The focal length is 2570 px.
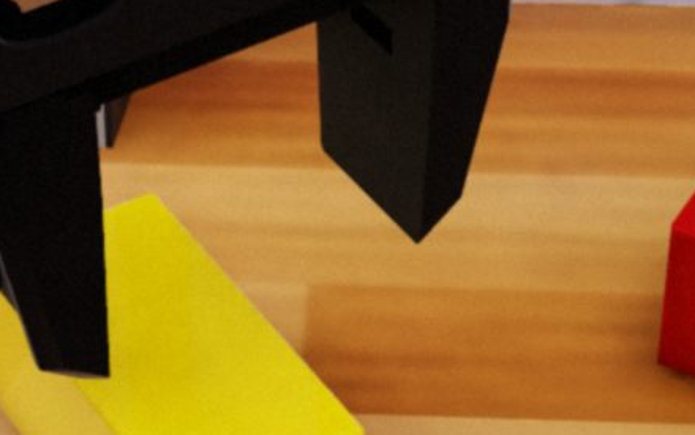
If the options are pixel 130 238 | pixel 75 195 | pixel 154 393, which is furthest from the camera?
pixel 130 238

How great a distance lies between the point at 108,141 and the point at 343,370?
2.76 inches

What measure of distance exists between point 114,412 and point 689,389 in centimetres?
9.8

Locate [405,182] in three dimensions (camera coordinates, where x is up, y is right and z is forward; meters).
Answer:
(0.005, 0.008, 0.356)

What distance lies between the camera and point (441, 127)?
13.62 inches

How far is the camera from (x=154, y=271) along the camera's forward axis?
0.380m

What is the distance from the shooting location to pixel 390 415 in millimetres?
400

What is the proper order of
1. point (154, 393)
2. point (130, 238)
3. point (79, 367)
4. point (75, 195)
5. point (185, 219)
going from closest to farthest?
point (75, 195) → point (79, 367) → point (154, 393) → point (130, 238) → point (185, 219)

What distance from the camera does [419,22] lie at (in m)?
0.336

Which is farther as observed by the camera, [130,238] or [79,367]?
[130,238]

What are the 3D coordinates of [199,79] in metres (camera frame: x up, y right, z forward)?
(0.025, -0.027, 0.467)

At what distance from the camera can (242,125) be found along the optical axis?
456 mm

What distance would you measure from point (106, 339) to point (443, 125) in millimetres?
54

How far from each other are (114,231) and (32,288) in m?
0.067

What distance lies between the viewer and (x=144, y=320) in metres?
0.371

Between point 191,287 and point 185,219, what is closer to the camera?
point 191,287

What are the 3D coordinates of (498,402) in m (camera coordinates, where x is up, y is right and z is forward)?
(-0.029, 0.023, 0.402)

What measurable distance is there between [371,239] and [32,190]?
0.427ft

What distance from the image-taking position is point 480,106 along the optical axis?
34.8 cm

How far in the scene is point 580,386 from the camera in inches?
15.94

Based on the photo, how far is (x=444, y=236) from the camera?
17.04 inches

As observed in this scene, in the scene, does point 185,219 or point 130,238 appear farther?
point 185,219
